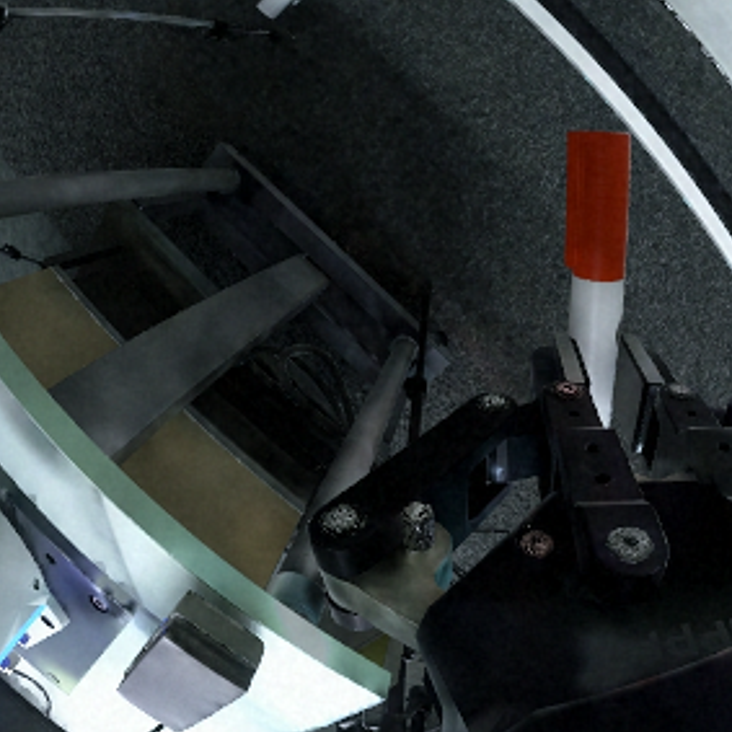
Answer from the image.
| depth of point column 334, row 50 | 78.7 centimetres |
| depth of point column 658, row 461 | 10.3 centimetres |
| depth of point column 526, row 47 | 71.2 centimetres |
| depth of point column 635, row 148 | 72.8 centimetres |
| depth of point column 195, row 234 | 97.7 centimetres |
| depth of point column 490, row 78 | 74.8 centimetres |
